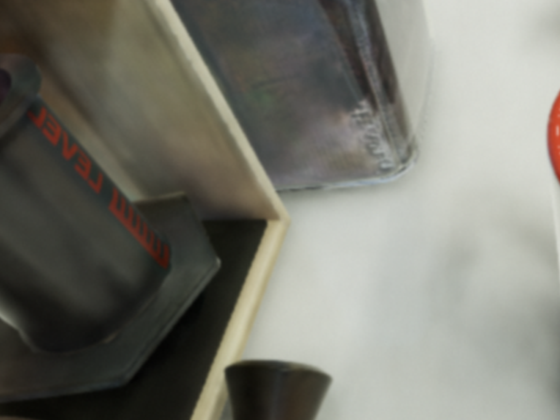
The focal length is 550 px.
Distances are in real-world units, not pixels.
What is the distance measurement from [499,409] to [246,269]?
0.426 ft

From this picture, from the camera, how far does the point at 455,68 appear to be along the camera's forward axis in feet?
1.088

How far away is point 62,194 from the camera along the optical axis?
0.201 meters

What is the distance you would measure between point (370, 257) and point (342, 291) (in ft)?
0.072

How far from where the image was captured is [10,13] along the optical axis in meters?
0.230

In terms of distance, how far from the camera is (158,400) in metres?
0.234

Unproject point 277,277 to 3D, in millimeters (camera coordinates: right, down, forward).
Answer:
(1, 33, 269)

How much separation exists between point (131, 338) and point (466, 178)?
168 millimetres

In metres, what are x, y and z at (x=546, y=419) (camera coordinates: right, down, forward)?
(0.094, 0.074, 0.177)

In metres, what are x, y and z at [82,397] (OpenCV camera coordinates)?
(-0.079, 0.079, 0.250)

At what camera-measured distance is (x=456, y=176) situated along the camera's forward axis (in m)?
0.269

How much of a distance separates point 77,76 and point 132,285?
89mm

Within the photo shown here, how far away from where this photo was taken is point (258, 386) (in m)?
0.193

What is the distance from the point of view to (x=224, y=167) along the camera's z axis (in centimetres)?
26.2

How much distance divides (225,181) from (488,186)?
5.02 inches

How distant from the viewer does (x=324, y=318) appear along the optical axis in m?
0.242

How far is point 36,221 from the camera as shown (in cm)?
19.7
